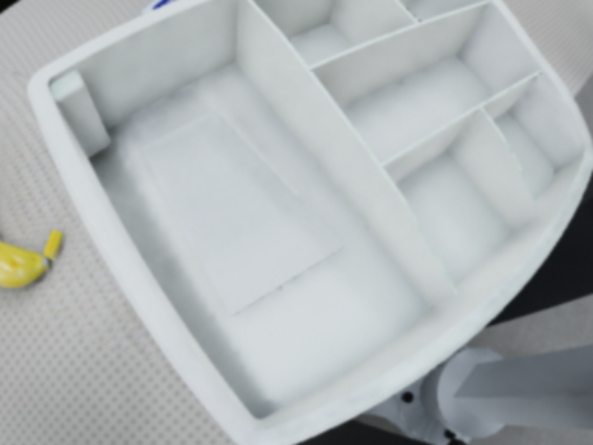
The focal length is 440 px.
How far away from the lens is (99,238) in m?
0.12

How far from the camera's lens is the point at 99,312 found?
33.8cm

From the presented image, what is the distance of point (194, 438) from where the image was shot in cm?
31.0

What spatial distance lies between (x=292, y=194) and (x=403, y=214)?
0.164 feet

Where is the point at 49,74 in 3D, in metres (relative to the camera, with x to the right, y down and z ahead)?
(-0.093, -0.054, 0.139)

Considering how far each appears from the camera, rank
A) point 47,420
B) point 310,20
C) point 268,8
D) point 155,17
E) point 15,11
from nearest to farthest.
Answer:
point 155,17 → point 268,8 → point 310,20 → point 47,420 → point 15,11

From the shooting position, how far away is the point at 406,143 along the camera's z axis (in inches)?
7.85

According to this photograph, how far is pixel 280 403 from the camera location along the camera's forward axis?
15.3cm

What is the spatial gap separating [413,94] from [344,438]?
20.89 inches

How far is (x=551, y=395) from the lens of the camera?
42.0 centimetres

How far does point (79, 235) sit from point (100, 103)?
22.7 centimetres

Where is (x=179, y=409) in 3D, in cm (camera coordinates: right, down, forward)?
(-9.8, 14.5, 31.7)

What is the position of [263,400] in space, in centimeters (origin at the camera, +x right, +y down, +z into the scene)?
(-1.4, 6.5, 15.3)

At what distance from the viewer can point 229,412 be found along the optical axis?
121 millimetres

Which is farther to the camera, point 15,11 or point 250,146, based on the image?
point 15,11

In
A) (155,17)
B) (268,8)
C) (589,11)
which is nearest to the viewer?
(155,17)

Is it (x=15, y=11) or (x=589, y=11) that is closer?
(x=15, y=11)

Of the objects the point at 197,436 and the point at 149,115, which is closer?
the point at 149,115

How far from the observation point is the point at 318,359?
16.0 centimetres

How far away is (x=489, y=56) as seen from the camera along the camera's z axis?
206 mm

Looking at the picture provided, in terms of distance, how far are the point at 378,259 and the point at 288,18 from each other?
0.408 feet

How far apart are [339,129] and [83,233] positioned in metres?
0.29
